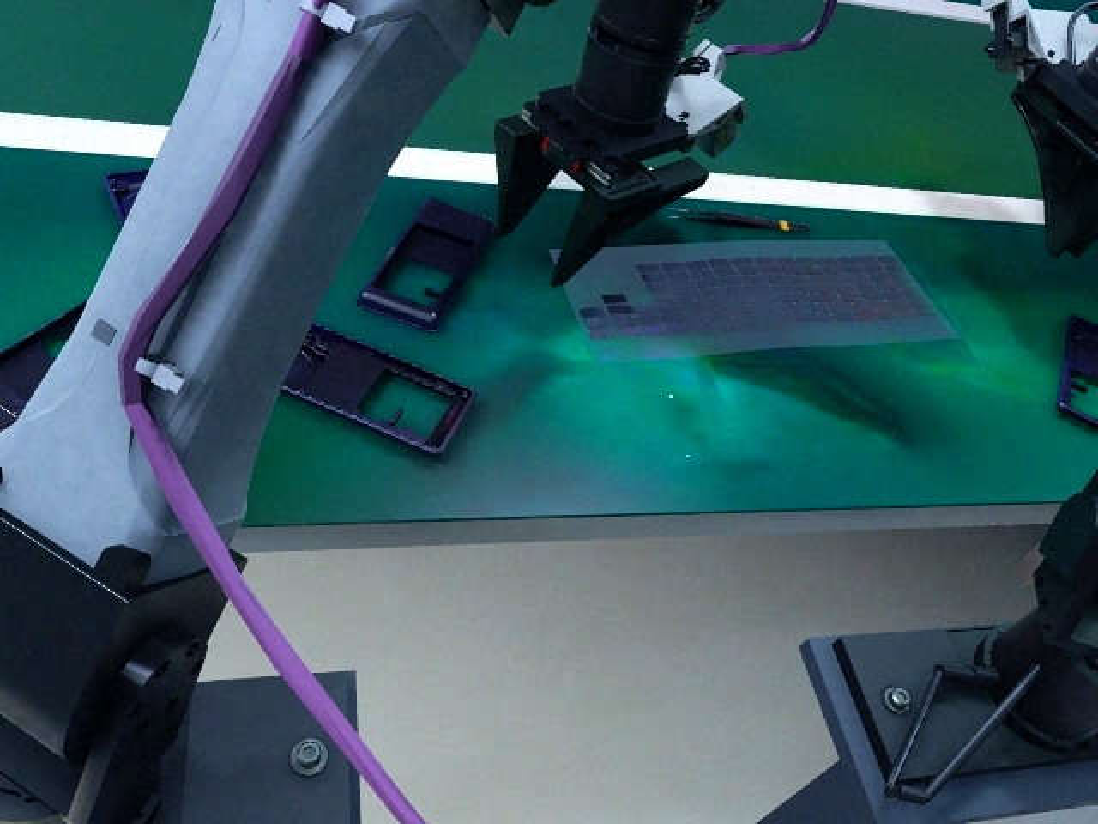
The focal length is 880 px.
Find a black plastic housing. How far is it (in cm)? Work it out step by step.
Location: (438, 239)
Opposite edges: (394, 245), (462, 285)
Apparent span = √((462 - 394)² + (285 - 245)²) = 79 px
Physical span ≈ 5.4 cm
Distance = focal length · physical span / apparent span = 880 · 5.4 / 79 = 60.2 cm
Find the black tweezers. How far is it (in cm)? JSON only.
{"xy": [764, 224], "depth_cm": 72.1}
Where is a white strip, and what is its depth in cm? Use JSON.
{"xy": [851, 194], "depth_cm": 79.2}
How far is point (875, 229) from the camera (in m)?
0.76
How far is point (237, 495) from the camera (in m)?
0.28
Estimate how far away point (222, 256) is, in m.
0.24
